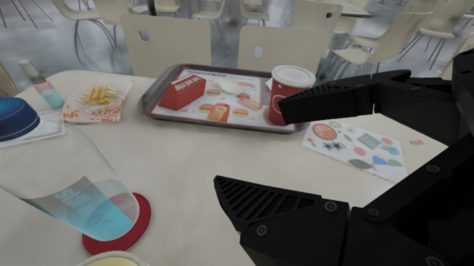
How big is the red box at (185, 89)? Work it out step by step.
True size: about 14.6 cm
Endpoints: (158, 105), (204, 79)
Apparent size = sqrt((204 - 158)^2 + (105 - 79)^2) = 53 px
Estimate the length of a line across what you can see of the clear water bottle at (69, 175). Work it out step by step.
True size: about 16.9 cm
Endpoints: (6, 141), (139, 213)
Apparent size = sqrt((139 - 6)^2 + (213 - 141)^2) = 151 px
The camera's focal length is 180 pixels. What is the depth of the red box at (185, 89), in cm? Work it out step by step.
Distance = focal length * true size / apparent size = 180 * 14.6 / 53 = 49.6 cm
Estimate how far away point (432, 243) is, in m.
0.050
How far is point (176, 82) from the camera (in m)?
0.455
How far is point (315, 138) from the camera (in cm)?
41.9
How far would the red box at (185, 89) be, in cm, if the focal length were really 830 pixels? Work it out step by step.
Distance = focal length * true size / apparent size = 830 * 14.6 / 53 = 228.6 cm
